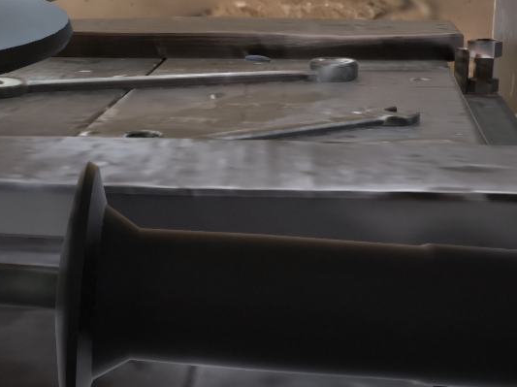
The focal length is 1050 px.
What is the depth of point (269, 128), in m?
0.512
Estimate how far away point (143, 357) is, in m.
0.231
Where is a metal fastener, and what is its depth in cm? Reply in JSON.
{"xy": [482, 58], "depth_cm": 73.1}
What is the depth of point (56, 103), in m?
0.607
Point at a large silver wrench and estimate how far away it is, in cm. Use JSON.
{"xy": [338, 71], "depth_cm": 66.0}
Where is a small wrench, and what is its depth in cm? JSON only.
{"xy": [286, 130], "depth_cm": 51.1}
